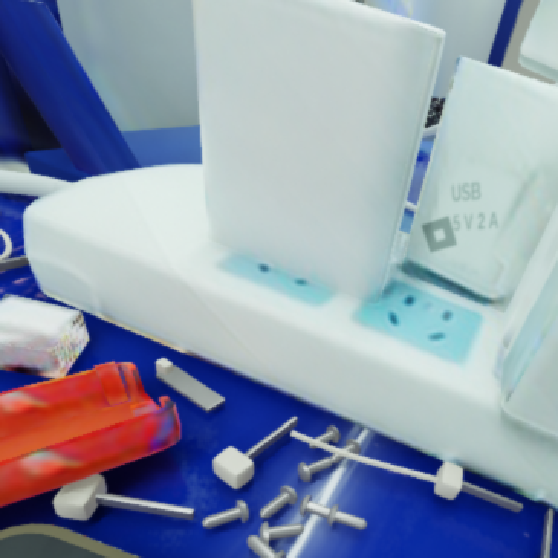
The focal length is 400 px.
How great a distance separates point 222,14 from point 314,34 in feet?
0.072

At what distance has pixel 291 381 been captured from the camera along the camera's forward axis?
11.5 cm

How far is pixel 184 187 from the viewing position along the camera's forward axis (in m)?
0.179

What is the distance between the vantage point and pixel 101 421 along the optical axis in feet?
0.340

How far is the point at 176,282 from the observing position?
0.125 metres

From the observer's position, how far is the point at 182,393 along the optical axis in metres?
0.114

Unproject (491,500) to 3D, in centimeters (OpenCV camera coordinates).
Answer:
(5.3, 5.6, 8.3)

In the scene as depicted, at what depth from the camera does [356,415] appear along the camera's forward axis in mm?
107

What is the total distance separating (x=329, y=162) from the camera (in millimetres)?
112

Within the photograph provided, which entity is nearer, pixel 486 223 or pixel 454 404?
pixel 454 404

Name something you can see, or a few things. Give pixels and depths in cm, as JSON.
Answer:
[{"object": "white usb charger", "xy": [361, 86], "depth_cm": 10.2}]

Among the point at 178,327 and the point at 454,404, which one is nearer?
the point at 454,404

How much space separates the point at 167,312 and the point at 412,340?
6.9 centimetres

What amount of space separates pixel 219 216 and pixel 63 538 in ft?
0.299

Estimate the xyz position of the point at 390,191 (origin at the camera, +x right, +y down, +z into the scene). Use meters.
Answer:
(0.028, -0.019, 0.105)

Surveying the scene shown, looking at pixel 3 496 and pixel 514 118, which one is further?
pixel 514 118

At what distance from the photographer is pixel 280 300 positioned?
11.6 cm
